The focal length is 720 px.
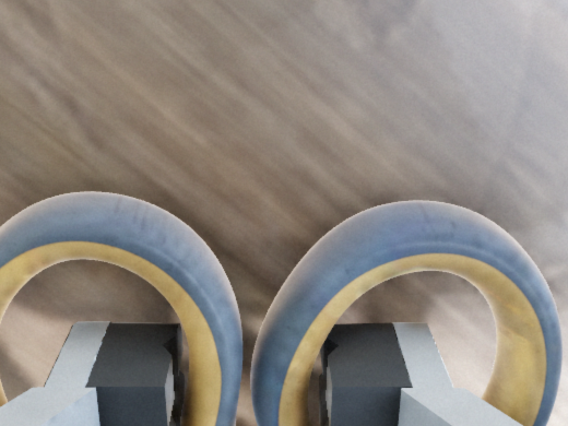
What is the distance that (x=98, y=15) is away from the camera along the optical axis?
101 mm

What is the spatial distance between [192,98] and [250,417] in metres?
0.06

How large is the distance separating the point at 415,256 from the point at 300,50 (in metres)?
0.04

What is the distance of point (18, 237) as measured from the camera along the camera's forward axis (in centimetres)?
8.3

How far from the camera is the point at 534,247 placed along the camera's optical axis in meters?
0.12

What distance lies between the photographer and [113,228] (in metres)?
0.08

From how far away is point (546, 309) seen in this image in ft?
0.29

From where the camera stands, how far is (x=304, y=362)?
0.296ft

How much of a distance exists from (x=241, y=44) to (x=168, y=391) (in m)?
0.05

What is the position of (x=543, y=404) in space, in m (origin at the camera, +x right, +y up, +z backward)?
(0.034, -0.025, -0.095)

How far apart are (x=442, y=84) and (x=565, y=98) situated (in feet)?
0.06

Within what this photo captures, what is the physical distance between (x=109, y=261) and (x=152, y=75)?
0.108 ft

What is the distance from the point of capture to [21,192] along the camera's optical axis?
112 mm

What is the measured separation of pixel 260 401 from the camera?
0.304 ft

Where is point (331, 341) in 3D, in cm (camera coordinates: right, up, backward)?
(0.6, -1.7, -9.4)

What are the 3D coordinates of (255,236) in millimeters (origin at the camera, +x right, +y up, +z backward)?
(-5, -4, -116)

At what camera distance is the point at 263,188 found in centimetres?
11.2

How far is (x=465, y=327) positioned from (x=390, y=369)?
0.04m
